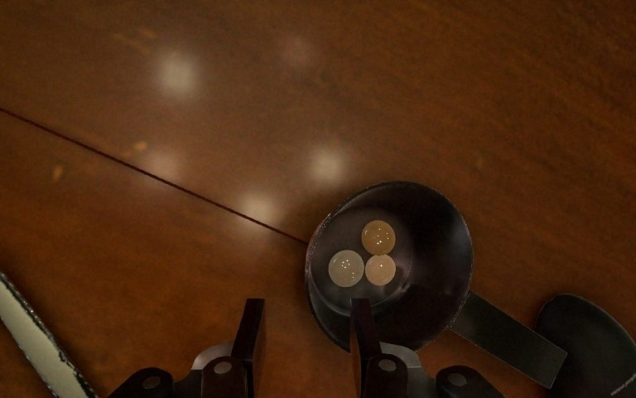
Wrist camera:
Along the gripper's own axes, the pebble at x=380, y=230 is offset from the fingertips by four centimetres right, zero centimetres up and eight centimetres forward.
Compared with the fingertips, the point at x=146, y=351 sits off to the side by eight centimetres left.
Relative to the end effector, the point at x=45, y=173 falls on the left.
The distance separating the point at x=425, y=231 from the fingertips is eleven centimetres.
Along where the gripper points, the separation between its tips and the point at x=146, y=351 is four centimetres.
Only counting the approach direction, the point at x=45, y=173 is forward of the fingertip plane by six centimetres.
